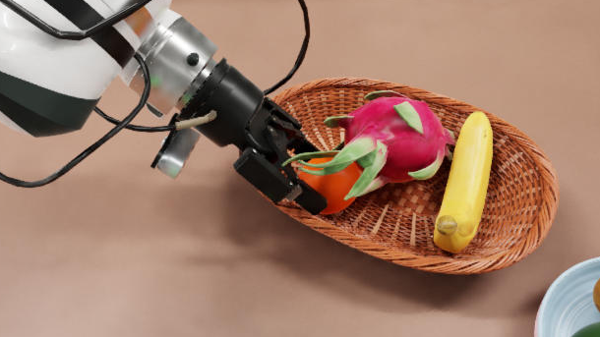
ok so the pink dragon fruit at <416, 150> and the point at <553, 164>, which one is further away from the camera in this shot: the point at <553, 164>
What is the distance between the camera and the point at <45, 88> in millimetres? about 293 mm
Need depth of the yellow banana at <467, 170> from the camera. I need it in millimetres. about 502 mm
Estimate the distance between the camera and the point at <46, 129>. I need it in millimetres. about 312 mm
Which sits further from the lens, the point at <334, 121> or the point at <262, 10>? the point at <262, 10>
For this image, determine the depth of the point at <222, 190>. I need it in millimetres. about 575 mm
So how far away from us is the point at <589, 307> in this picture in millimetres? about 437 mm
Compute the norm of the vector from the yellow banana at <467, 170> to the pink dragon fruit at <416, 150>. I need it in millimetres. about 63 mm
